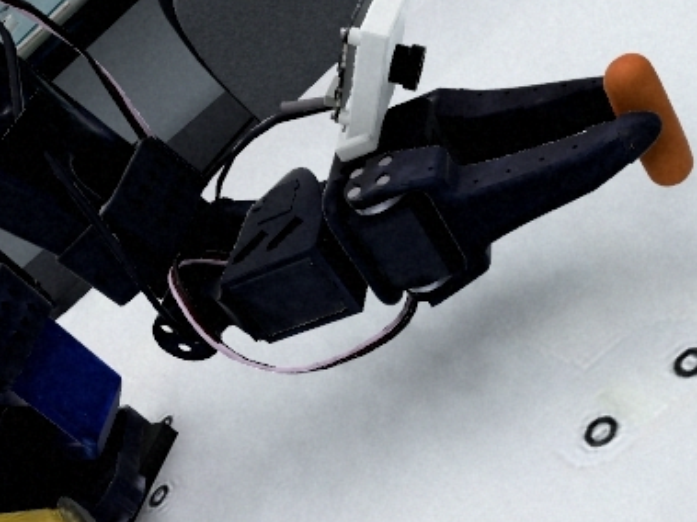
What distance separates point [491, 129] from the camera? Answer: Around 12.8 in
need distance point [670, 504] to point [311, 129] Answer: Around 14.9 in
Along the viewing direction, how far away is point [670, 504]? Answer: Around 10.2 in
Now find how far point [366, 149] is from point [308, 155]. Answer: Around 10.4 in
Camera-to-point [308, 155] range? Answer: Around 22.5 in
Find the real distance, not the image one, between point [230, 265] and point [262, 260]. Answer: Around 0.6 in
